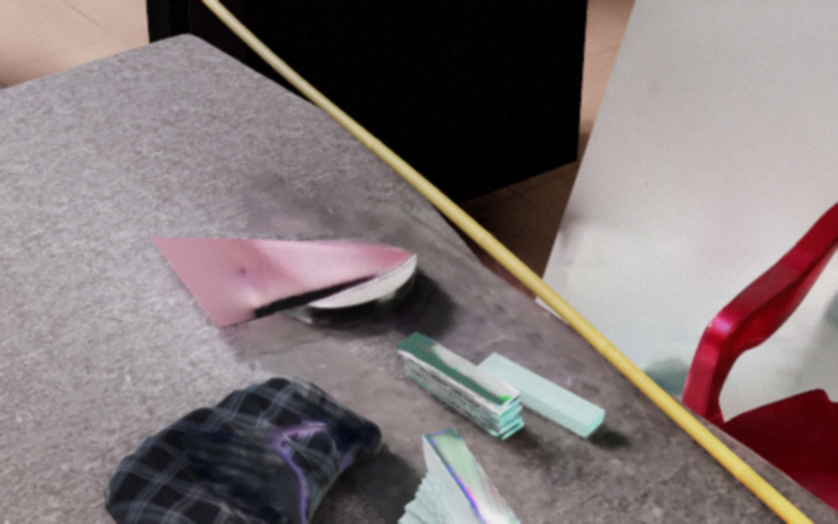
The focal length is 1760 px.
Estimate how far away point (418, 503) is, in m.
1.393
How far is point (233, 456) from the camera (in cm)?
145.4
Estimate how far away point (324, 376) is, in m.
1.603
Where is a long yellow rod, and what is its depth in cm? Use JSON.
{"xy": [451, 212], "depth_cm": 183.0}
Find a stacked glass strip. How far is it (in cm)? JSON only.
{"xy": [420, 347], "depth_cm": 158.7}
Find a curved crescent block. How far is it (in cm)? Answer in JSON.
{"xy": [365, 300], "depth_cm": 166.9}
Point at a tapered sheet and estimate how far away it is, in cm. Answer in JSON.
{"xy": [237, 294], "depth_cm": 165.0}
